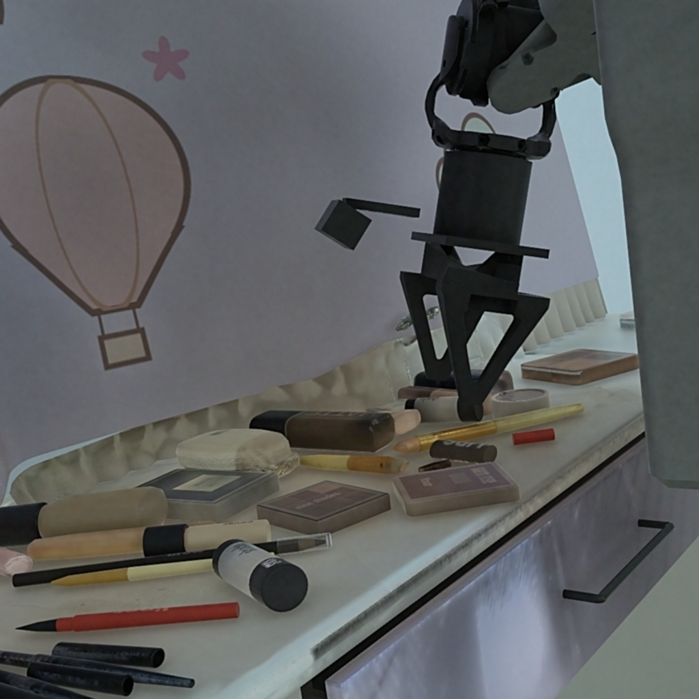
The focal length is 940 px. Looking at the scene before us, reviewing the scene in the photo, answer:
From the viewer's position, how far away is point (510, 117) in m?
1.108

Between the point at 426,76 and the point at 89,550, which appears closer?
the point at 89,550

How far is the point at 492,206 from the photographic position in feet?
1.910

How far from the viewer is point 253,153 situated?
0.821m

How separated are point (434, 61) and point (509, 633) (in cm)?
65.5

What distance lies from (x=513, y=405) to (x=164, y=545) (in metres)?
0.322

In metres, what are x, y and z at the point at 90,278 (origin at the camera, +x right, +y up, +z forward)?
(-0.207, 0.056, 0.747)

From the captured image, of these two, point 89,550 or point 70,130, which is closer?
point 89,550

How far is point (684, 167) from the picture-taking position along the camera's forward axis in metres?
0.306

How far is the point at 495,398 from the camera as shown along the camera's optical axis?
2.530ft

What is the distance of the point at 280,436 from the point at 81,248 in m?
0.222

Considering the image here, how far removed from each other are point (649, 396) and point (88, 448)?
0.524 m

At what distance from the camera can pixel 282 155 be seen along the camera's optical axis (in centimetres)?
83.0

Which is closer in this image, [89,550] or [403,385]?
[89,550]

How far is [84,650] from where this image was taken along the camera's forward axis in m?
0.423

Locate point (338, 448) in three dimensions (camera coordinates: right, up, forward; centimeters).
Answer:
(-0.9, -7.7, 72.8)

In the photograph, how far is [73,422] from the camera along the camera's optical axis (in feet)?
2.421
